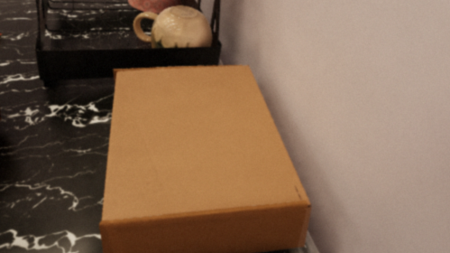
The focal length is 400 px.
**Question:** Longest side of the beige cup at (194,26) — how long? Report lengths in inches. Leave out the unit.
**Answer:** 5.4

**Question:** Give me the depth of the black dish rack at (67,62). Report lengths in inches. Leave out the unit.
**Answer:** 22.7

